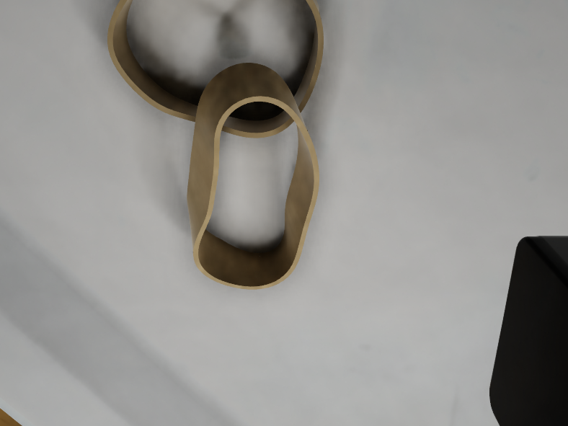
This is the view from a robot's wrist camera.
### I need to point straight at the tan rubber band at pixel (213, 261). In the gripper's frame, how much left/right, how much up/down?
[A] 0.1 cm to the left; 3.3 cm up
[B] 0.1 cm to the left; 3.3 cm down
[B] 0.1 cm to the left; 3.3 cm down

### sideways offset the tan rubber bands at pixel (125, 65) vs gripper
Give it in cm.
1.9 cm to the left

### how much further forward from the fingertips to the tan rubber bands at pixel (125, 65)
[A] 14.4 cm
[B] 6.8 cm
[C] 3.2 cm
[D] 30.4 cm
[B] 6.8 cm

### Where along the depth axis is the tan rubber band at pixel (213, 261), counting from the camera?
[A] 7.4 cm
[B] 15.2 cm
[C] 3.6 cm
[B] 15.2 cm

